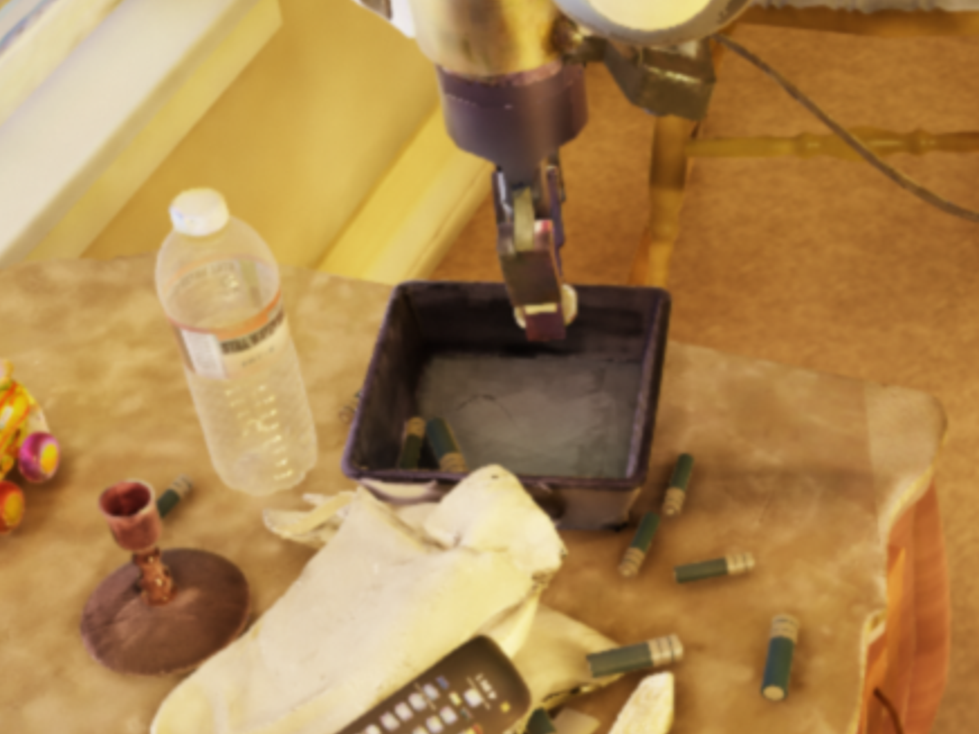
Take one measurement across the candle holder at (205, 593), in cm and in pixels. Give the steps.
Real size ≈ 8.3 cm
Opposite edges: (90, 652), (186, 548)
Size in pixels = √((186 - 90)² + (652 - 548)²) = 142 px
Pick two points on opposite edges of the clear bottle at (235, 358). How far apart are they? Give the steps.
Real size ≈ 6.1 cm
Opposite edges: (184, 371), (293, 344)
Size in pixels = √((293 - 184)² + (371 - 344)²) = 112 px
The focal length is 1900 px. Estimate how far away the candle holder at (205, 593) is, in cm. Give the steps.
Distance = focal length · real size / size in pixels = 1900 · 8.3 / 142 = 111.1 cm
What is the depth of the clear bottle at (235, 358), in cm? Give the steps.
Distance = focal length · real size / size in pixels = 1900 · 6.1 / 112 = 103.5 cm
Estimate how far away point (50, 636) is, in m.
1.049
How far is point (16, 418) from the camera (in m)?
1.119
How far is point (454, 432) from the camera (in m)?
1.132
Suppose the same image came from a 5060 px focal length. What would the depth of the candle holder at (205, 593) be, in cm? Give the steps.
Distance = focal length · real size / size in pixels = 5060 · 8.3 / 142 = 295.8 cm
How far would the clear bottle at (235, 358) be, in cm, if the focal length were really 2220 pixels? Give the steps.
Distance = focal length · real size / size in pixels = 2220 · 6.1 / 112 = 120.9 cm
